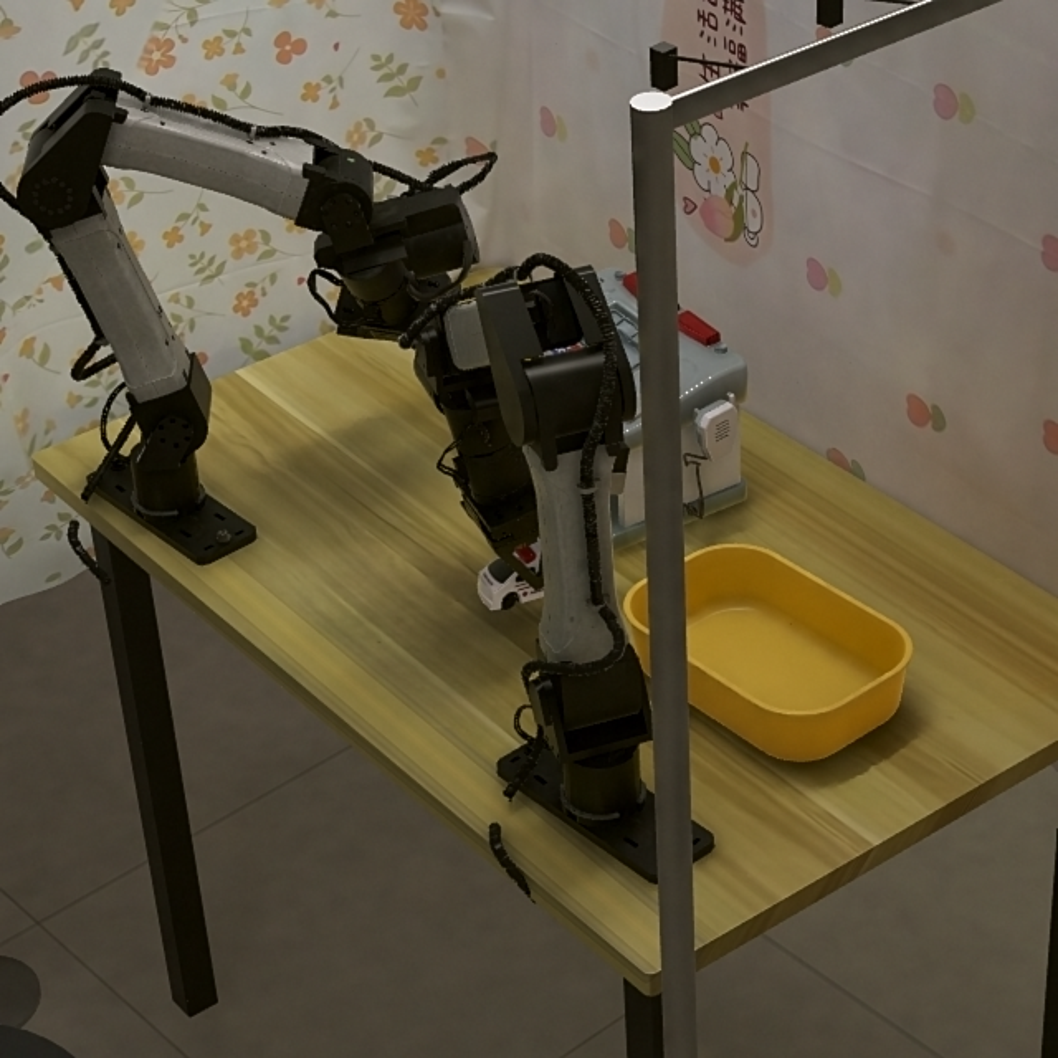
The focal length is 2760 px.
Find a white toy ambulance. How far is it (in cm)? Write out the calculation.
Pixel: (498, 576)
Endpoints: (479, 573), (523, 603)
Size in the image = sqrt((523 - 479)**2 + (603 - 573)**2) = 53 px
Actual size ~ 4.8 cm
Distance = focal length * actual size / size in the image = 2760 * 4.8 / 53 = 250.0 cm
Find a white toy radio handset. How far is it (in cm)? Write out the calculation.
Pixel: (716, 422)
Endpoints: (715, 402), (715, 461)
Size in the image = 461 - 402 = 59 px
Actual size ~ 5.5 cm
Distance = focal length * actual size / size in the image = 2760 * 5.5 / 59 = 257.3 cm
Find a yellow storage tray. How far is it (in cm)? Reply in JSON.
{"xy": [776, 676], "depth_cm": 238.8}
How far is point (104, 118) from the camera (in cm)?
237.4
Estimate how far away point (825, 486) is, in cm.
263.2
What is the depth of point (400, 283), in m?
2.525
